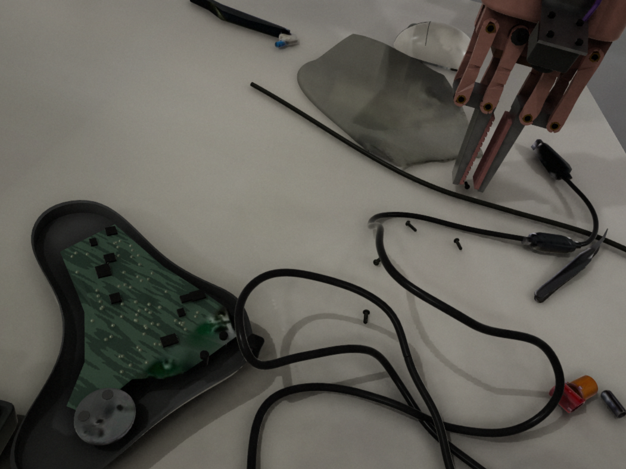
1. Kindly provide the distance between the black cable at (539, 241) and the dark handle at (228, 12).
A: 405 millimetres
B: 576 millimetres
A: 405 millimetres
2. I need to know which is nearer the camera, the dark handle or the long black cord at (339, 137).
A: the long black cord
B: the dark handle
A: the long black cord
3. How wide does the hand have to open to take the small grey disc?
A: 37 millimetres
B: 22 millimetres
B: 22 millimetres
4. For this image, determine the depth of the grey curved shell.
A: 499 millimetres
B: 1226 millimetres
C: 319 millimetres
D: 783 millimetres
A: 499 millimetres
5. Please determine how far apart the long black cord at (339, 137) and the small black cylinder at (612, 404) are.
A: 264 millimetres
B: 481 millimetres
C: 878 millimetres
A: 264 millimetres
